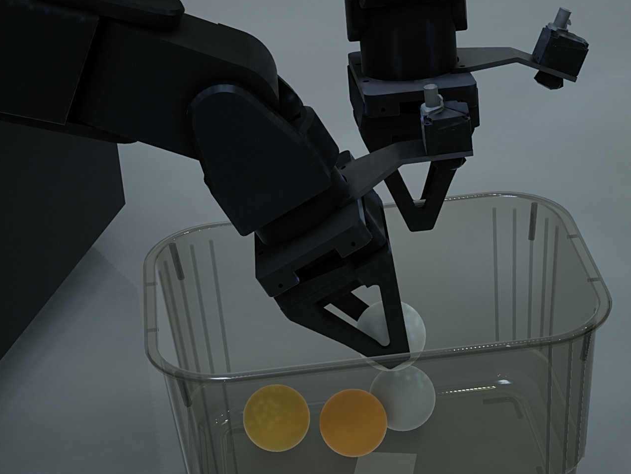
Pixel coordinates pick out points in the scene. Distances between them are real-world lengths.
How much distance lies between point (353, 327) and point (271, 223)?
0.265ft

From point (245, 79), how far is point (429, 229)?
213mm

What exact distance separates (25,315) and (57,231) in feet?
0.230

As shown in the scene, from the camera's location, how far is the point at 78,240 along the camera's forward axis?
123.1 centimetres

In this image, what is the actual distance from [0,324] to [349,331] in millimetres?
265

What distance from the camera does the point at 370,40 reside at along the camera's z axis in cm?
102.3

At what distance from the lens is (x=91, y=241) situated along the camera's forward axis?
4.110 feet

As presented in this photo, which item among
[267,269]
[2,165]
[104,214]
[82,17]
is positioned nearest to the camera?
[82,17]

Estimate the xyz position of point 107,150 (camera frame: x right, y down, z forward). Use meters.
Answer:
(-0.150, -0.062, 1.272)

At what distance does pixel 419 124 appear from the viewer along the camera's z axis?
1.030 m

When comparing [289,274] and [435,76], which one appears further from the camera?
[435,76]

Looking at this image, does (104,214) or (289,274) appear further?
(104,214)

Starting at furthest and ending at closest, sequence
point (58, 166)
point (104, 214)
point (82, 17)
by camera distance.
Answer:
point (104, 214) > point (58, 166) > point (82, 17)

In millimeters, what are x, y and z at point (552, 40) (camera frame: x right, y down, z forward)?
(139, -115, 1035)

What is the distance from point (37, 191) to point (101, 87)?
0.887ft

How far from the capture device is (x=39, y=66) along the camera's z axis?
0.884 meters

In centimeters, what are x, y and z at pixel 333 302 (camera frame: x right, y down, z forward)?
(1.1, 3.8, 101.5)

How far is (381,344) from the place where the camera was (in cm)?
98.7

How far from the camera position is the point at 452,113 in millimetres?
944

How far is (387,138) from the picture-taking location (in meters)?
1.032

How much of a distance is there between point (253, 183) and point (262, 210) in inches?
0.66

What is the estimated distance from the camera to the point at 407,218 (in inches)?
42.11

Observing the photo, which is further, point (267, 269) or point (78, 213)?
point (78, 213)
